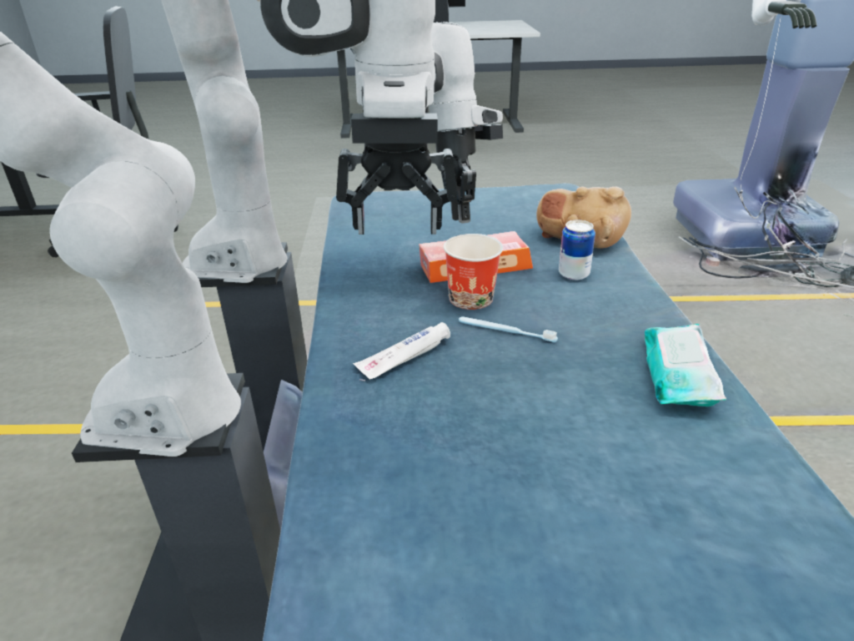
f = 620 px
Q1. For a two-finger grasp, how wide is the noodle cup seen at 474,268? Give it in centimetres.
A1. 9.4

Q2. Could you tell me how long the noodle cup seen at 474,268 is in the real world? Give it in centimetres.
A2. 15.2

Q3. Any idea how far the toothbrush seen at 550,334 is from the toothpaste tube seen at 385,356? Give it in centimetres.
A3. 29.4

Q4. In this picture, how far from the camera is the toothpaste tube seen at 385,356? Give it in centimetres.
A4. 103.5

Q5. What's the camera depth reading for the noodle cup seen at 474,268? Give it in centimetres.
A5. 113.5

